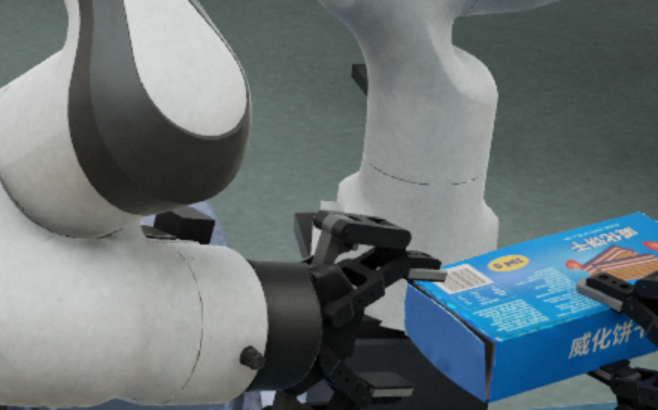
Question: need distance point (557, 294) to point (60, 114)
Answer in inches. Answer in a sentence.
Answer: distance from point (557, 294) to point (60, 114) is roughly 17.0 inches

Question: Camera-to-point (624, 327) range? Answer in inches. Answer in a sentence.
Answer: From where the picture was taken, point (624, 327) is about 39.6 inches away.

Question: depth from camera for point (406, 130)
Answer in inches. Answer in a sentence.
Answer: From the viewpoint of this photo, point (406, 130) is 49.5 inches away.

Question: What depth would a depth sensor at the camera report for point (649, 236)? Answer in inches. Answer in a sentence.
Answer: Along the camera's viewing axis, point (649, 236) is 42.6 inches out.

